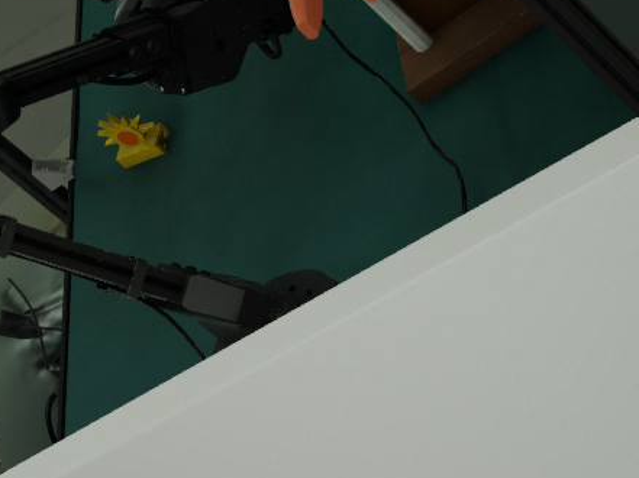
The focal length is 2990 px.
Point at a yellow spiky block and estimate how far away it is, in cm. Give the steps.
Pixel: (139, 136)
Opposite edges: (97, 134), (165, 147)
Size in pixels = sqrt((165 - 97)^2 + (147 - 134)^2) = 69 px
True size: about 6.3 cm
Distance from the camera = focal length * true size / size in pixels = 2990 * 6.3 / 69 = 273.0 cm
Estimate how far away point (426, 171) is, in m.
2.399
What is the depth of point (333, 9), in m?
2.630
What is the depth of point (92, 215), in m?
2.713
